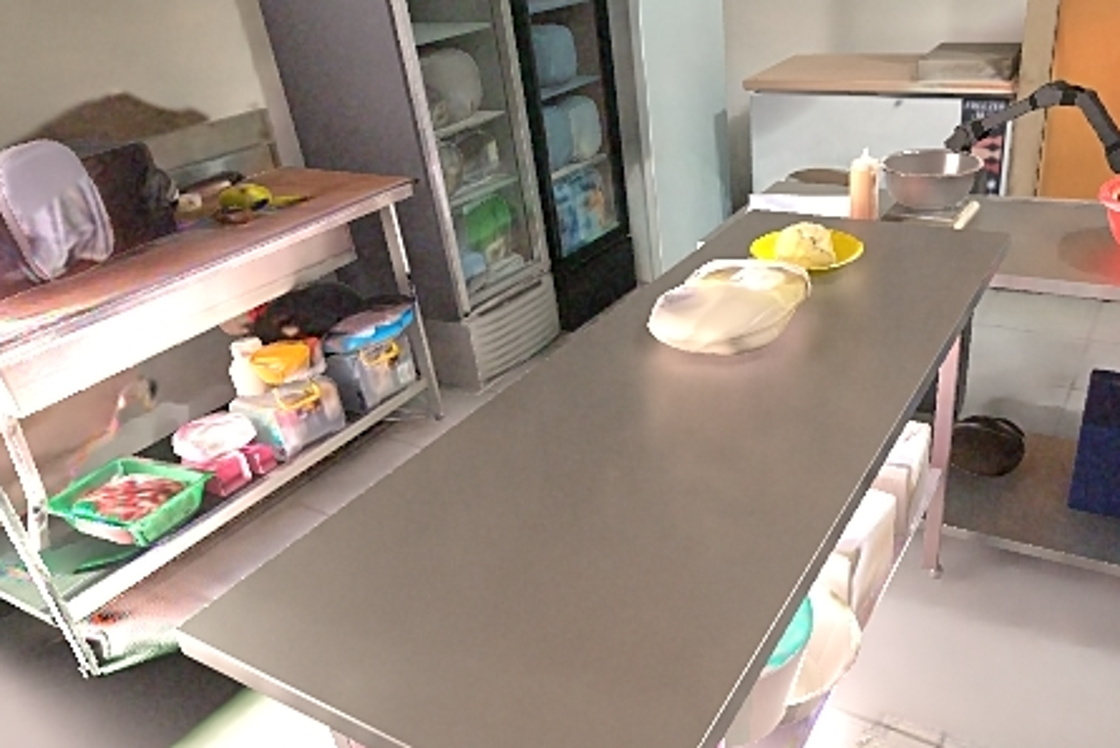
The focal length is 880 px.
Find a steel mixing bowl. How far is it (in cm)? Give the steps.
Position in the image: (914, 187)
Opposite edges: (885, 178), (974, 178)
Span in pixels = 974 - 885 = 89 px
Physical span ~ 19.9 cm
Depth = focal length * physical span / span in pixels = 880 * 19.9 / 89 = 196.8 cm
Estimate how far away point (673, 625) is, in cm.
91.1
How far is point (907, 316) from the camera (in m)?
1.52
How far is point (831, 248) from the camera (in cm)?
172.2
